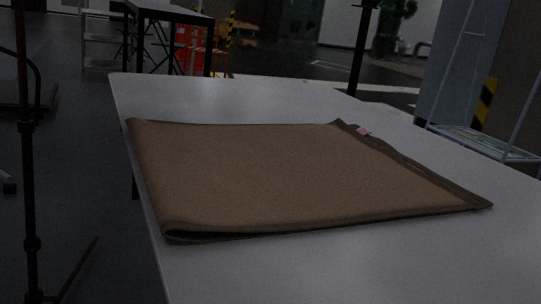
How far back from the lens is the brown towel at x=225, y=191? Answer in a sentence. -> Seen from the camera, the brown towel at x=225, y=191 lies at a depth of 452 millimeters.
Can you measure pixel x=160, y=204 to the brown towel at x=225, y=191? Answer in a sentence. -> The Euclidean distance from pixel x=160, y=204 to the brown towel at x=225, y=191 measures 86 millimeters.
closer one? pixel x=160, y=204 / pixel x=413, y=147
Answer in a sentence. -> The nearer to the camera, of pixel x=160, y=204 and pixel x=413, y=147, is pixel x=160, y=204.
Check if pixel x=287, y=143 is closer to camera than pixel x=191, y=108. -> yes
Out of pixel x=16, y=250 and pixel x=336, y=108, which is closer in? Answer in a sentence. -> In this photo, of pixel x=16, y=250 and pixel x=336, y=108, the one closer to the camera is pixel x=336, y=108.
Guess how far pixel x=53, y=247 is from the lens. Answer in a sentence. -> From the look of it, pixel x=53, y=247 is 1636 millimeters from the camera.
